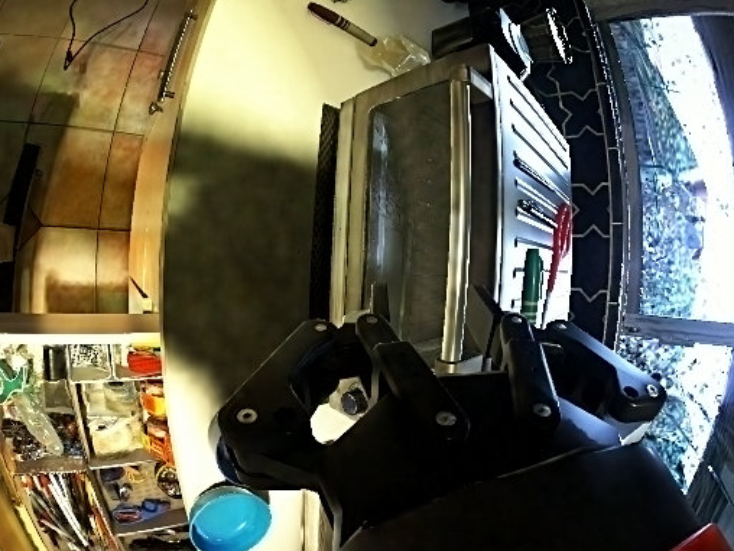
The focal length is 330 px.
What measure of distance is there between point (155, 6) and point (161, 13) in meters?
0.050

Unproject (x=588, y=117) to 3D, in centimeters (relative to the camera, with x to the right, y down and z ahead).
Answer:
(46.4, -32.9, 53.6)

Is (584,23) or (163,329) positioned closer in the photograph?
(163,329)

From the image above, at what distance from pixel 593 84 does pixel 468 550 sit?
80.9cm

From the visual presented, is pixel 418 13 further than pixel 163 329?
Yes

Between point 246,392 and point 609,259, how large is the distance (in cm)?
67.0

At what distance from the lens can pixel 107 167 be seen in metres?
0.889

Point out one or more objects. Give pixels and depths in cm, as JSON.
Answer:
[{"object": "blue bowl", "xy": [227, 527], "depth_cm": 34.5}, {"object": "blue scissors", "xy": [150, 512], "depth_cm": 41.0}]

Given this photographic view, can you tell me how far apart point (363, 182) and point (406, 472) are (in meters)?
0.352

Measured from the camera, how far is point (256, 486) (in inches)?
3.03

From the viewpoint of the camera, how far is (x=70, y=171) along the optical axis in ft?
2.591

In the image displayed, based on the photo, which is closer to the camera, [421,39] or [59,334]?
[59,334]

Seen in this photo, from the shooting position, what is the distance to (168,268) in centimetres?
30.9

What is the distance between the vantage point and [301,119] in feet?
1.337

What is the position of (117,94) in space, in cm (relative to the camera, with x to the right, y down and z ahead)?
(-92.1, -66.6, 86.3)

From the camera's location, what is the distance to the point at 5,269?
1.903ft

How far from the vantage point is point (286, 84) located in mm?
386

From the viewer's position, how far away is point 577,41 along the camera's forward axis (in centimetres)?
52.3
